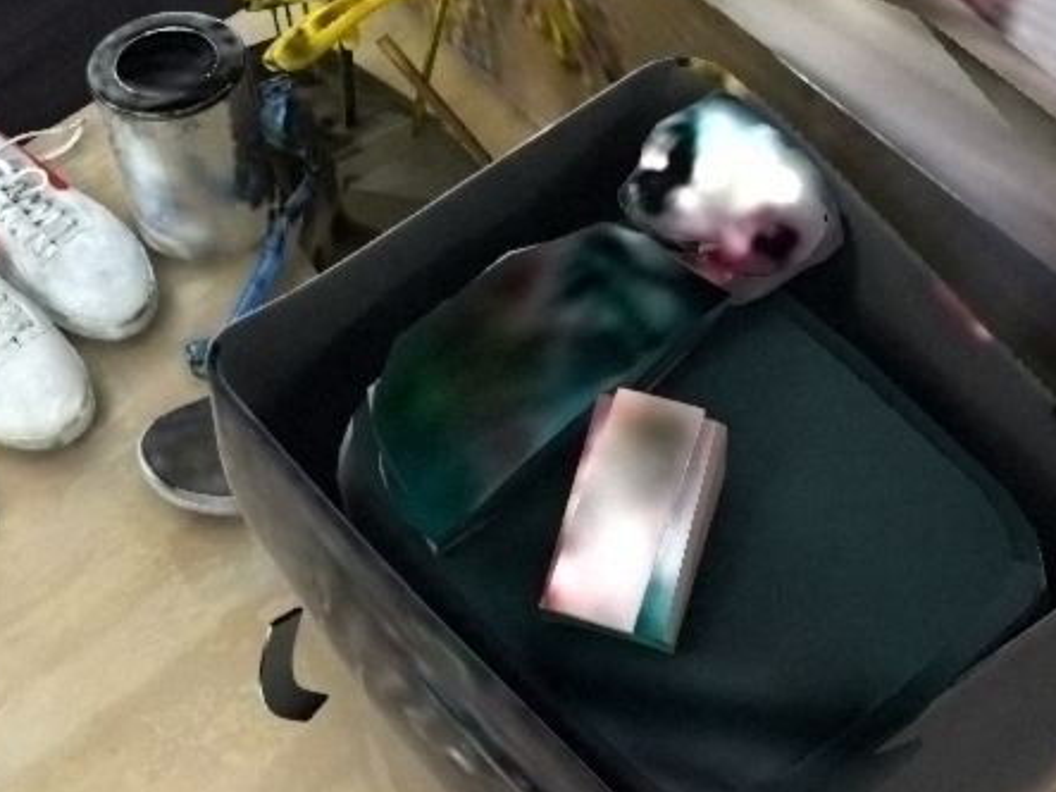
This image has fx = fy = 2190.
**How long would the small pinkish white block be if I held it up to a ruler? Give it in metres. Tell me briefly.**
That's around 0.11 m.

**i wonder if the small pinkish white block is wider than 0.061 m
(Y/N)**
N

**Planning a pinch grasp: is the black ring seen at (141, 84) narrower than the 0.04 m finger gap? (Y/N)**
N

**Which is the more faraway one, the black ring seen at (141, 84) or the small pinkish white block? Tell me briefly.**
It's the black ring.

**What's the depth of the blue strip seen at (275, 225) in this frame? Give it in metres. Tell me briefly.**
About 1.45 m.

